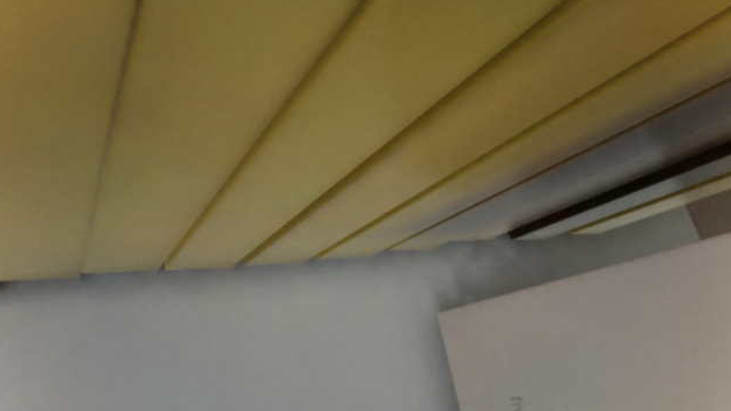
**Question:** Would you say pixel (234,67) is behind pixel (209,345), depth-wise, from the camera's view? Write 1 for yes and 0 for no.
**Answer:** 0

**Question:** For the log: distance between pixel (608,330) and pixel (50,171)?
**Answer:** Straight line: 10.4 cm.

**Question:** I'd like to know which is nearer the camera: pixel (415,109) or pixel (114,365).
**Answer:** That's pixel (415,109).

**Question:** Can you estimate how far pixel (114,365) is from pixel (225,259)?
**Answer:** The distance is about 4.1 cm.

